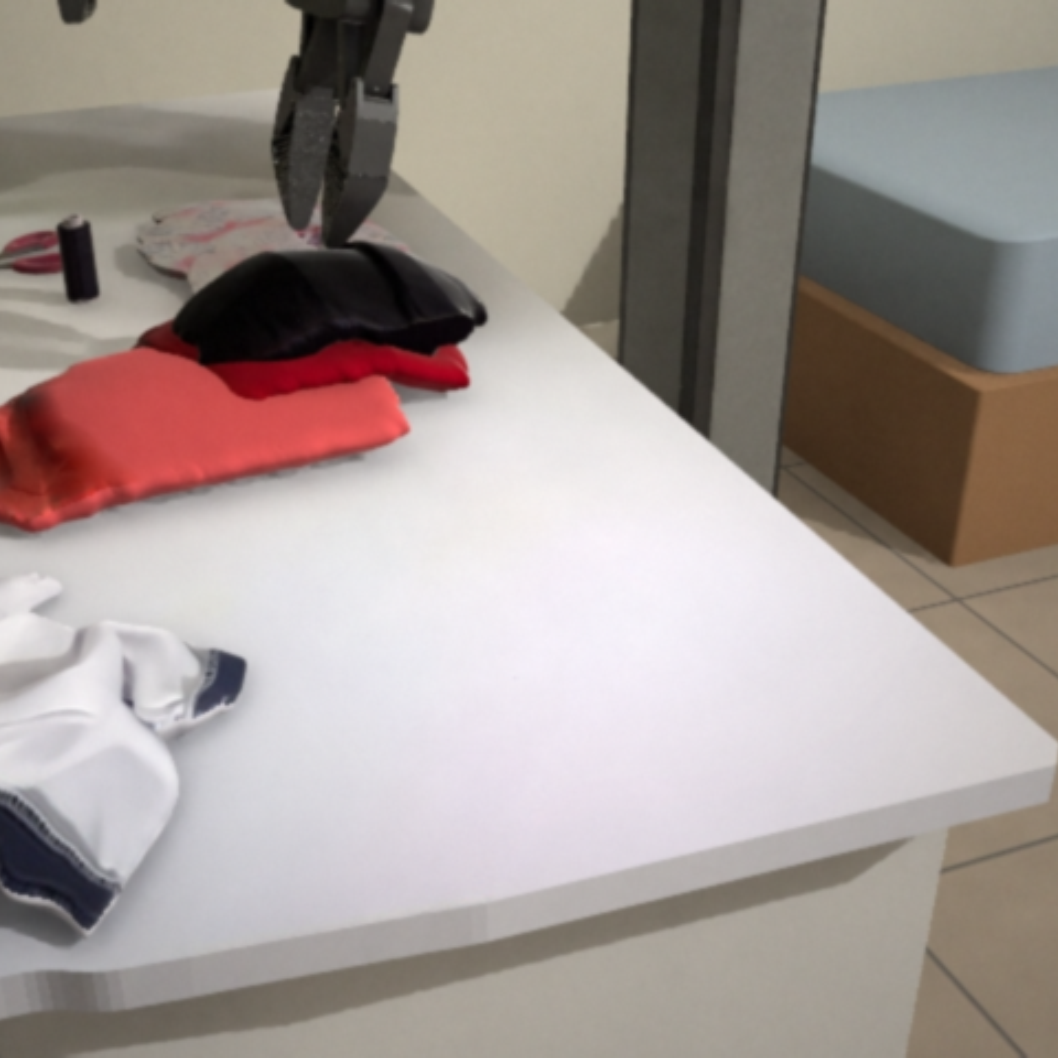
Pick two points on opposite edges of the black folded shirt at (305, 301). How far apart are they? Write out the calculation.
Real size ≈ 17.7 cm
Edge pixels: (183, 307), (475, 295)
Apparent size = √((475 - 183)² + (307 - 295)²) = 292 px
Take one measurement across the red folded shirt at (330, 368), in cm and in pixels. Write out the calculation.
Real size ≈ 15.1 cm
Edge pixels: (216, 374), (466, 362)
Apparent size = √((466 - 216)² + (374 - 362)²) = 250 px
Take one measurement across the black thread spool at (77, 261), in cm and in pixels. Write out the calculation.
Real size ≈ 6.2 cm
Edge pixels: (71, 214), (84, 303)
Apparent size = √((84 - 71)² + (303 - 214)²) = 90 px
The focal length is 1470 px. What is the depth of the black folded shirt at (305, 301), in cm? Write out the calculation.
Depth = focal length · real size / apparent size = 1470 · 17.7 / 292 = 89.1 cm
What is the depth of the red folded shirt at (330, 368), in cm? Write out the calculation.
Depth = focal length · real size / apparent size = 1470 · 15.1 / 250 = 88.8 cm
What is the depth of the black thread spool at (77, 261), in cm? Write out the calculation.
Depth = focal length · real size / apparent size = 1470 · 6.2 / 90 = 101.3 cm
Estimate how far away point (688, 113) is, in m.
1.14
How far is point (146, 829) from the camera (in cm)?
52.4
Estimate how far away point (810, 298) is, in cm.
233.4
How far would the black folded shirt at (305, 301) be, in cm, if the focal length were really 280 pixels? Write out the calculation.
Depth = focal length · real size / apparent size = 280 · 17.7 / 292 = 17.0 cm
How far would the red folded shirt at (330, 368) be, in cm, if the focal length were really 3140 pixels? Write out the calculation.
Depth = focal length · real size / apparent size = 3140 · 15.1 / 250 = 189.7 cm
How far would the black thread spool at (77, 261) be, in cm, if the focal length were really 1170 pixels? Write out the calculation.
Depth = focal length · real size / apparent size = 1170 · 6.2 / 90 = 80.6 cm
